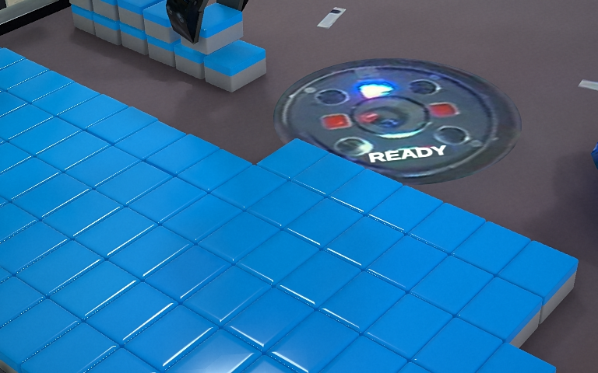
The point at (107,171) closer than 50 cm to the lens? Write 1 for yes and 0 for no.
0
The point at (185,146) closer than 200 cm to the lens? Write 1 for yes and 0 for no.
1
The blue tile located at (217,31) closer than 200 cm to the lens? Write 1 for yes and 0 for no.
1
